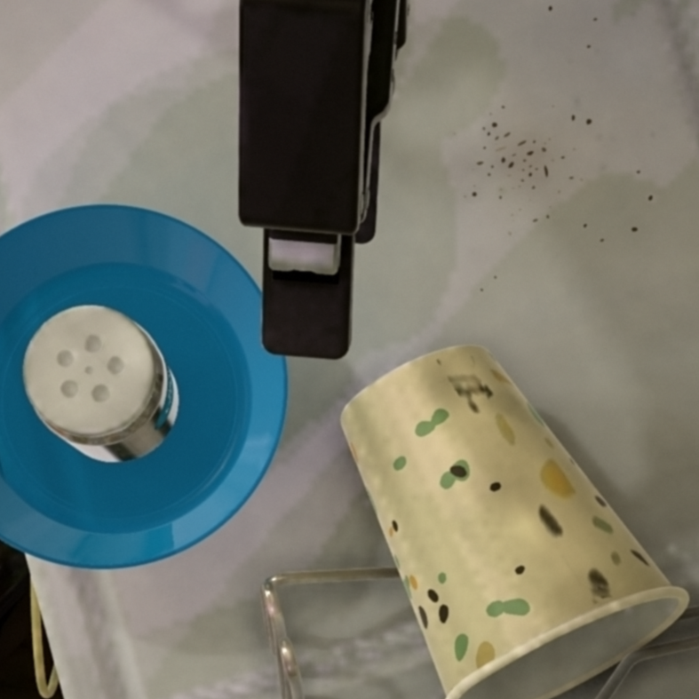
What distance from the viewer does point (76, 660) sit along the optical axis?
675 mm

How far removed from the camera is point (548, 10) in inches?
27.93

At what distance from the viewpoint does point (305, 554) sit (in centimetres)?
68.1

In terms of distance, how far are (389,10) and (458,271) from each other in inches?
9.33

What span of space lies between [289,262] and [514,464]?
0.169 metres

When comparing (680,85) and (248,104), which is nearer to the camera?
(248,104)

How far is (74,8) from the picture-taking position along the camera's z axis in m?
0.705

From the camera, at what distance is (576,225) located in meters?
0.699

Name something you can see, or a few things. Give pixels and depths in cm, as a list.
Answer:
- cream spotted paper cup [510, 591]: 59.1 cm

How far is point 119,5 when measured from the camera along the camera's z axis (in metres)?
0.706

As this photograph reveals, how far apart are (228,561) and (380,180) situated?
0.472 ft

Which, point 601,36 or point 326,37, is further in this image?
point 601,36

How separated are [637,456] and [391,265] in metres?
0.109

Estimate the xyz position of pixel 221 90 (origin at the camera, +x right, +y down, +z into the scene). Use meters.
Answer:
(-0.045, -0.092, 0.703)

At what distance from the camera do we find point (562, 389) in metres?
0.691

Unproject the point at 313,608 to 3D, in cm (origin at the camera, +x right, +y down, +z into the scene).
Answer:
(-1.2, 8.9, 67.9)

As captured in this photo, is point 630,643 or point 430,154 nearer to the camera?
point 630,643

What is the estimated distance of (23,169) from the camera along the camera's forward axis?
69.7 centimetres
